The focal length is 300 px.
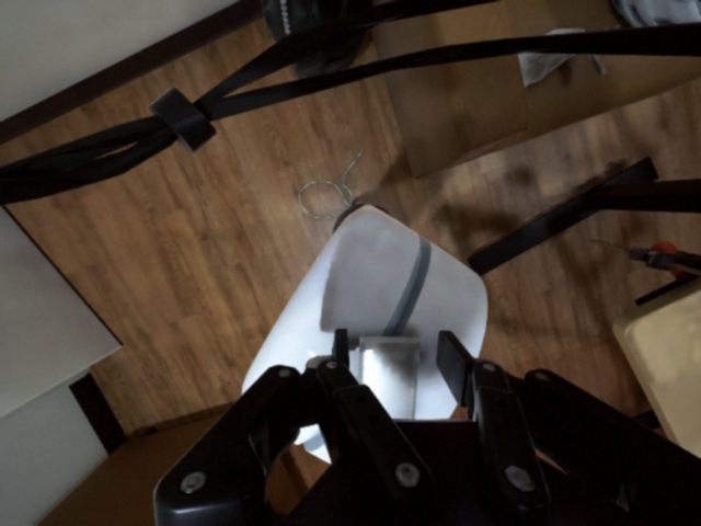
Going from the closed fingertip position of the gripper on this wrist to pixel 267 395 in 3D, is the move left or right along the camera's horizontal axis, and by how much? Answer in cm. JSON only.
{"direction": "left", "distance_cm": 5.1}

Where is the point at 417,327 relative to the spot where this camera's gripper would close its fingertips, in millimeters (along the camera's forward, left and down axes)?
(13, -18, -7)

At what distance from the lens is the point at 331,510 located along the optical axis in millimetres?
65

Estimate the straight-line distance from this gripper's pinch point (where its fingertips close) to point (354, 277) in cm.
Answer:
4.5

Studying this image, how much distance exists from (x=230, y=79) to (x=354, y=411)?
10.9 cm

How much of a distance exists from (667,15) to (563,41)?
0.73m

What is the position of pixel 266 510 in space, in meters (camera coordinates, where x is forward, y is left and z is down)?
(0.071, 0.020, 0.059)

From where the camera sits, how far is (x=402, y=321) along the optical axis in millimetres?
185

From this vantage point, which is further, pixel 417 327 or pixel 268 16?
pixel 268 16

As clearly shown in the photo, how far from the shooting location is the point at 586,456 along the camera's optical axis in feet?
0.32

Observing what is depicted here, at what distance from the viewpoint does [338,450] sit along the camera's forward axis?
0.10 metres

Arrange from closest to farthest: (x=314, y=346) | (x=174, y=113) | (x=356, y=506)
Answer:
1. (x=356, y=506)
2. (x=174, y=113)
3. (x=314, y=346)

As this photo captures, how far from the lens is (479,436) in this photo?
8.6cm

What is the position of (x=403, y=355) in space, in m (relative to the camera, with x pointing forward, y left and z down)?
(0.164, -0.029, 0.051)

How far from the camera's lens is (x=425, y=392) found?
0.18m

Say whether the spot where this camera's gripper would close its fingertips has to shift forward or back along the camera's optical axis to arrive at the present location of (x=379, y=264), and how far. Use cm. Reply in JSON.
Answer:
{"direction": "forward", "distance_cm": 2.2}

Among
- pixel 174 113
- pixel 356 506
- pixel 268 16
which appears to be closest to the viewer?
pixel 356 506

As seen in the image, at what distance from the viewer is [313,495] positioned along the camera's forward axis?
2.67 inches

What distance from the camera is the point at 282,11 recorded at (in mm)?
801

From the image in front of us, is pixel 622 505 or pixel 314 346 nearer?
pixel 622 505

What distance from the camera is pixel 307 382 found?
0.12 m

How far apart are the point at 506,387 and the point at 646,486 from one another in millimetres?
40

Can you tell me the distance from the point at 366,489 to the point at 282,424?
0.167 ft

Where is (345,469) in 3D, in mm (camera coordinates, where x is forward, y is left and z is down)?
(75, 1, 52)

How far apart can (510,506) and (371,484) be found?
0.03 m

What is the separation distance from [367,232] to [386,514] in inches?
6.25
